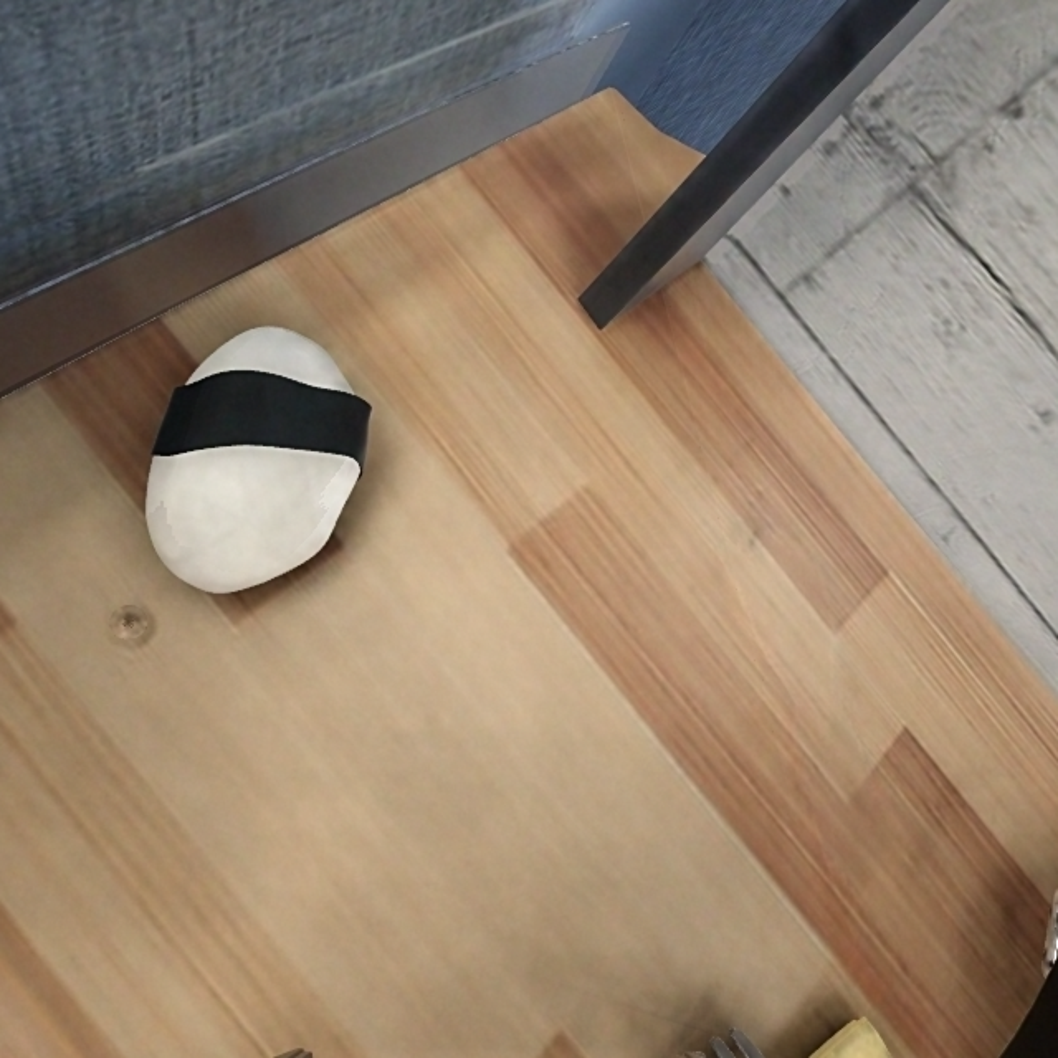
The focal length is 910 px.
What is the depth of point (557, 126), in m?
0.264
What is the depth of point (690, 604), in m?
0.232
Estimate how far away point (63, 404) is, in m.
0.191
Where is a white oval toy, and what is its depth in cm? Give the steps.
Pixel: (291, 448)
Edges: (187, 583), (314, 342)
Span in the image = sqrt((314 - 187)^2 + (583 - 342)^2) = 272 px
Actual span: about 5.4 cm
Distance = focal length * actual span / span in the image = 910 * 5.4 / 272 = 18.1 cm
